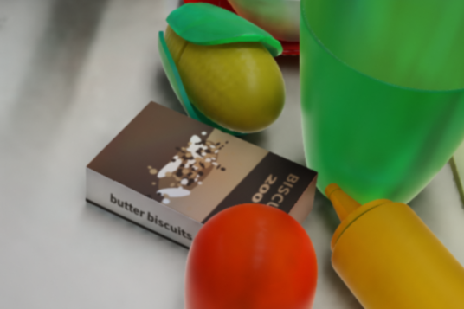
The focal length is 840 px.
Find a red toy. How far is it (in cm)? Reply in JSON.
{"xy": [268, 288], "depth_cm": 23.8}
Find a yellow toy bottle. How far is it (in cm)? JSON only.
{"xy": [402, 248], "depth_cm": 27.9}
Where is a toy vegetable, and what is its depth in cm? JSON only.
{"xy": [232, 65], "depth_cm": 32.6}
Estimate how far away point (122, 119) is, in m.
0.358
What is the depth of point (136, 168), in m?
0.312
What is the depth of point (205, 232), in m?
0.248
